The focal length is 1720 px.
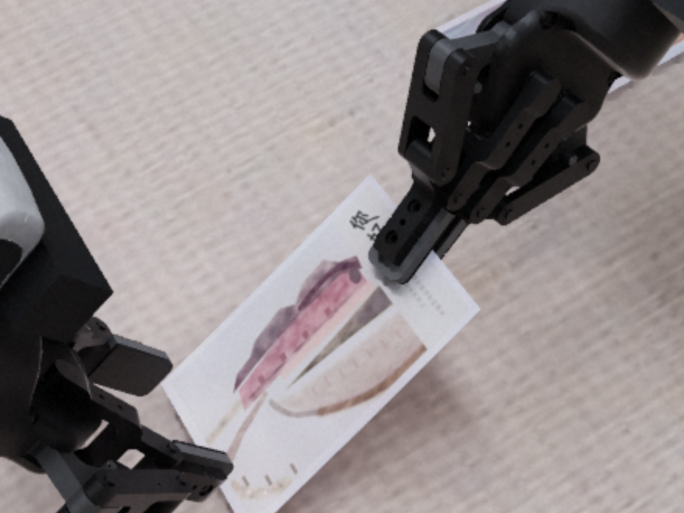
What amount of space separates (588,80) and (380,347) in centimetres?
14.3

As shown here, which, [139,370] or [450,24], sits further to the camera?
[450,24]

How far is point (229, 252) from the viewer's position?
84.2cm

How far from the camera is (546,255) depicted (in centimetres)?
82.4

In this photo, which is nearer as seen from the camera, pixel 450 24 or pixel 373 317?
pixel 373 317

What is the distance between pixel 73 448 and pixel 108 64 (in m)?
0.345

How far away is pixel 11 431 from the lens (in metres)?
0.610

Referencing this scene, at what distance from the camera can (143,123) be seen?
0.899 metres

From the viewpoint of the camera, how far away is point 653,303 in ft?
2.630

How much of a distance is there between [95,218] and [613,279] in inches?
10.17

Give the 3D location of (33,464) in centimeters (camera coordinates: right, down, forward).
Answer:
(-11.2, 7.5, 62.4)

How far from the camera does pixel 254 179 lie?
0.869 meters

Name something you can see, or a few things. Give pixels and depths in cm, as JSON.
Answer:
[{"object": "white postcard", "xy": [279, 404], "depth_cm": 74.5}]

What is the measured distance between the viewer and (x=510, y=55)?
0.684m

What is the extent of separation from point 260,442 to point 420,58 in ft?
0.601

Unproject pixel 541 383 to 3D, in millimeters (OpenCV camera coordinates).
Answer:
(91, 58, 781)

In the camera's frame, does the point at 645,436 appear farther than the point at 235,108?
No

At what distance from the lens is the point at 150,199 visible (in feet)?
2.845
